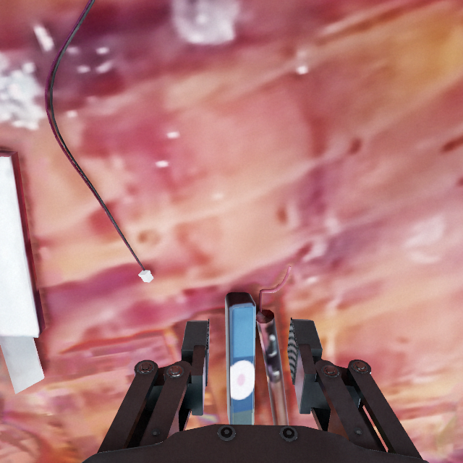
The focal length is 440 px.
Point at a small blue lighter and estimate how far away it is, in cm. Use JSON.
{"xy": [240, 357], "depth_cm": 20.1}
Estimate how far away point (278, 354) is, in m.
0.205
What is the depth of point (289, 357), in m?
0.169
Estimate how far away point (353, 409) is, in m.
0.129
